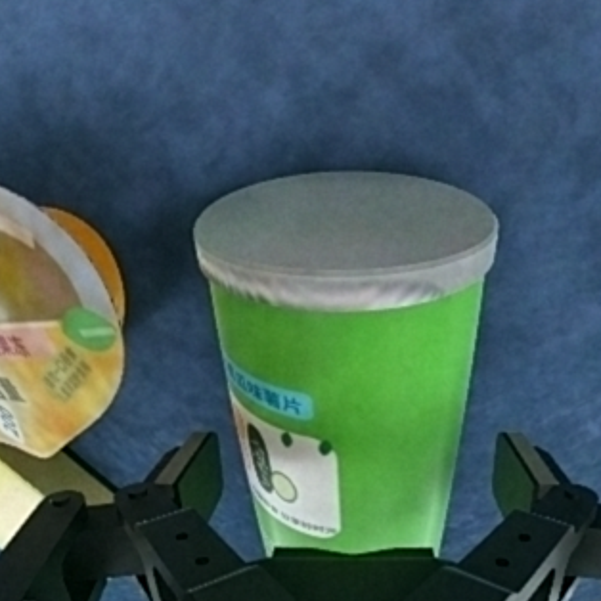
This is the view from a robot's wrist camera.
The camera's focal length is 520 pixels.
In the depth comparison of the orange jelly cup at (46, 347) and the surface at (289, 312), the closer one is the surface at (289, 312).
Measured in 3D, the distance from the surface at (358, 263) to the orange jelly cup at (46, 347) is 10 centimetres.
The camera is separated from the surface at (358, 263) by 9 centimetres.
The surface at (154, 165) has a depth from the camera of 15 centimetres.
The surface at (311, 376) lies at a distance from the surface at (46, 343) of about 9 centimetres.
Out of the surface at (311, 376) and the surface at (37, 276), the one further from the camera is the surface at (37, 276).
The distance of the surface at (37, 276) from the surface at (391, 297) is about 10 centimetres.
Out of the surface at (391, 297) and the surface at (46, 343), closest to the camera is the surface at (391, 297).
